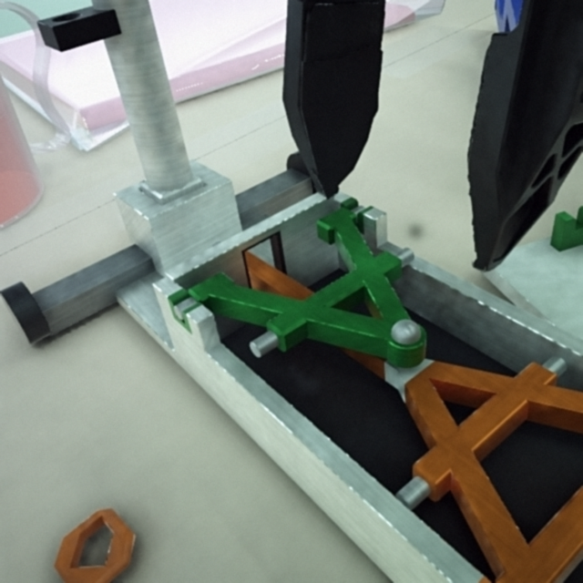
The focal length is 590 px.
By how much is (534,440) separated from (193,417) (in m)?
0.106

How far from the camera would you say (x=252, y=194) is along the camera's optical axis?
283mm

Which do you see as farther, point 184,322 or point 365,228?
point 365,228

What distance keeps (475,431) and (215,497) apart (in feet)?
0.255

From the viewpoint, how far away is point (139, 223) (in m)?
0.241

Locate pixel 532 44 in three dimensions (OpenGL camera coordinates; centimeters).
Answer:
(4.3, 4.4, -10.4)

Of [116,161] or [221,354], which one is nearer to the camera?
[221,354]

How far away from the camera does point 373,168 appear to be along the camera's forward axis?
0.321 m

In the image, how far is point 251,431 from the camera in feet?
0.597

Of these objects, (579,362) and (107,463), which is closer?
(579,362)

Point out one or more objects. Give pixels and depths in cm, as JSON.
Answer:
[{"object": "long lever", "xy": [471, 442], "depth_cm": 14.5}, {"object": "short lever", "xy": [249, 305], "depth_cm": 17.8}, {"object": "pillar", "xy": [138, 77], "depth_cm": 21.1}]

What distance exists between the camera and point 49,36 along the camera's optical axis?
0.194 metres

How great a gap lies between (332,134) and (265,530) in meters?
0.112

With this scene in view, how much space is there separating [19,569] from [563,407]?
0.500 ft

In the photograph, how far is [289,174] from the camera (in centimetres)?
29.4

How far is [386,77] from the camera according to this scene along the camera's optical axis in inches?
16.79

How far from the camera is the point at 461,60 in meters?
0.435

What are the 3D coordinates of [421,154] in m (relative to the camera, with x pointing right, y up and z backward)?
(0.072, 0.076, -0.327)
